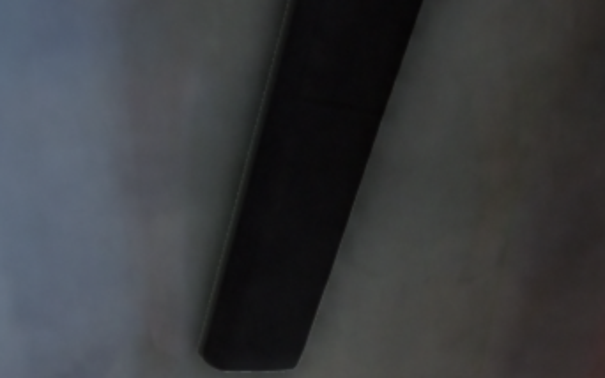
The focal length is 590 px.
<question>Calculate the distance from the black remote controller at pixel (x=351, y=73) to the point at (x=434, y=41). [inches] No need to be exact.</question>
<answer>2 inches</answer>
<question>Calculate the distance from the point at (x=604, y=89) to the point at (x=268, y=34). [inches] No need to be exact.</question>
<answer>7 inches</answer>
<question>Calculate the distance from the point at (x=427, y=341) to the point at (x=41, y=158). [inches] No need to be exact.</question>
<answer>8 inches</answer>
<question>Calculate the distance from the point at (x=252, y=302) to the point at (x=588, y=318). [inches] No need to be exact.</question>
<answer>9 inches</answer>
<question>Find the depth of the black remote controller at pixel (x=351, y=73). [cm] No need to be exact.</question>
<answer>I'd say 21 centimetres.</answer>
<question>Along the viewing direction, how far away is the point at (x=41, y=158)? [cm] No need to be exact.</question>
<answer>Looks like 22 centimetres.</answer>
